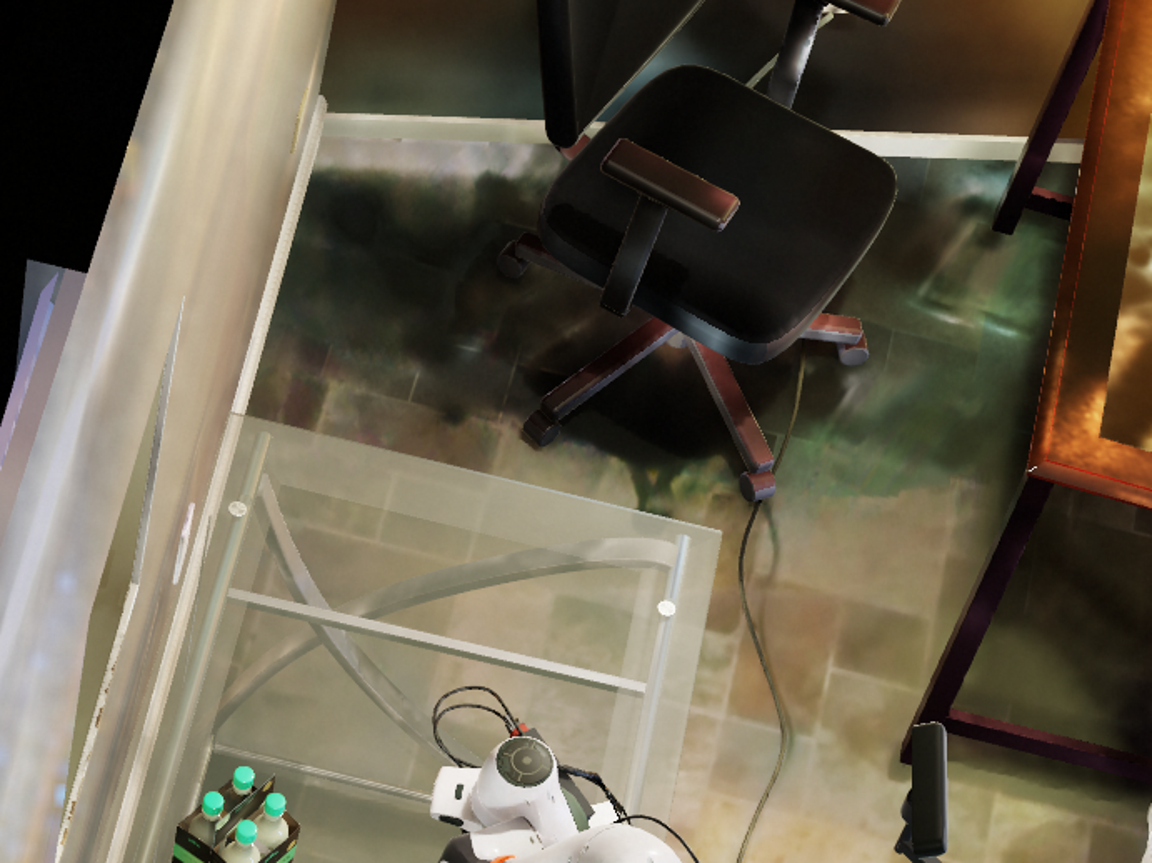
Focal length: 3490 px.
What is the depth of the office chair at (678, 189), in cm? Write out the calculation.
Physical size ≈ 56.2 cm
Opposite edges: (555, 179), (891, 209)
Size in the image = √((891 − 555)² + (209 − 179)²) = 337 px
Distance from the camera = focal length × physical size ÷ size in the image = 3490 × 56.2 ÷ 337 = 582.0 cm
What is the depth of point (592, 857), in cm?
382.8
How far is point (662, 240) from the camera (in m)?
5.62
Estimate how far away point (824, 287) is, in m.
5.62
